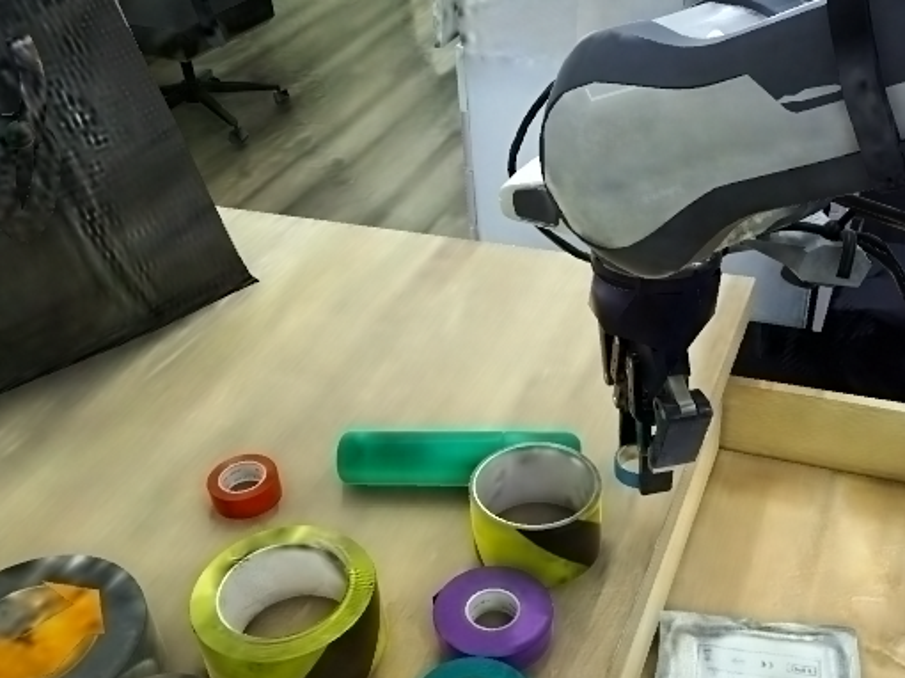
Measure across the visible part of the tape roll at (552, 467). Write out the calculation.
True span: about 8.2 cm
Edge pixels: (472, 514), (601, 514)
Span in the image = 601 - 472 = 129 px
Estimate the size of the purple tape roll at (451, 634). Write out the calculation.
True span: about 7.3 cm
Edge pixels: (433, 618), (553, 618)
Span in the image = 553 - 433 = 120 px
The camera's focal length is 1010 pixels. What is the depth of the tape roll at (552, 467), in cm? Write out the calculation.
Depth = focal length * true span / span in the image = 1010 * 8.2 / 129 = 64.2 cm
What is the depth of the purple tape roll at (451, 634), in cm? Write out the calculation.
Depth = focal length * true span / span in the image = 1010 * 7.3 / 120 = 61.4 cm
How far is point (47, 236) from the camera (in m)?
0.838
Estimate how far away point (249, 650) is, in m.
0.566
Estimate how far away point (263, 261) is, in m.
1.030
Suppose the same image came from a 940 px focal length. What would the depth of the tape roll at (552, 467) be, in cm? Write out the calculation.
Depth = focal length * true span / span in the image = 940 * 8.2 / 129 = 59.8 cm
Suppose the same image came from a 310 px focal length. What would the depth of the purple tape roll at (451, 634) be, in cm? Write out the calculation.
Depth = focal length * true span / span in the image = 310 * 7.3 / 120 = 18.9 cm
